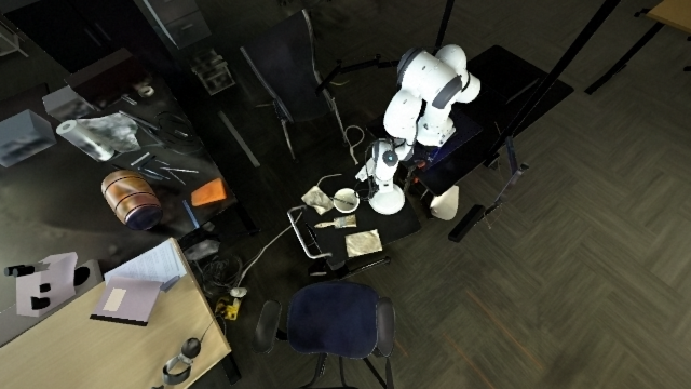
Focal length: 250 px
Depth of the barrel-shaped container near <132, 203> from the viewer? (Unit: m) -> I'd say 1.32 meters.
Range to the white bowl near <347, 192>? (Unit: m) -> Looks like 1.32 meters.
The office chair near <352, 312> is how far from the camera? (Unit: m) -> The camera is 1.28 meters from the office chair near <352, 312>.
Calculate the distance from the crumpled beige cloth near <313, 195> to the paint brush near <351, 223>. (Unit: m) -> approx 0.26 meters
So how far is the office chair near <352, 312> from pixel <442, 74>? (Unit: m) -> Roughly 1.13 meters in a straight line.
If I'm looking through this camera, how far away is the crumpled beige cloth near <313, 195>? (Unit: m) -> 1.36 meters from the camera.
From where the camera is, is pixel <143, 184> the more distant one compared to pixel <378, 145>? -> yes
